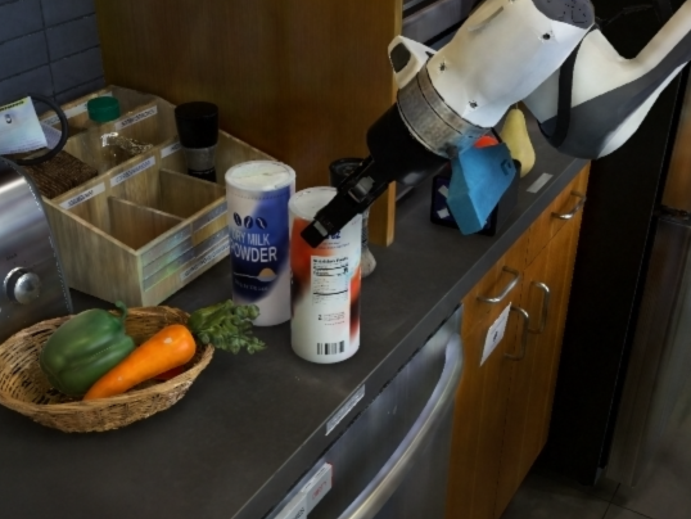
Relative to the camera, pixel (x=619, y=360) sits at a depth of 1.86m.
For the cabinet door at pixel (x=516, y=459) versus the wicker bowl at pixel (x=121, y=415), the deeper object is the cabinet door.
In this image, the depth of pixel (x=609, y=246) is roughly 1.76m.
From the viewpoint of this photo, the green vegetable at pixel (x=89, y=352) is 0.92m away.
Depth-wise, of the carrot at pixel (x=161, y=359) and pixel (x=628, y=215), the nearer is the carrot at pixel (x=161, y=359).
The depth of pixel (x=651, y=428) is 1.94m.
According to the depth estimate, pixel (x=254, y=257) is 1.04m from the camera.
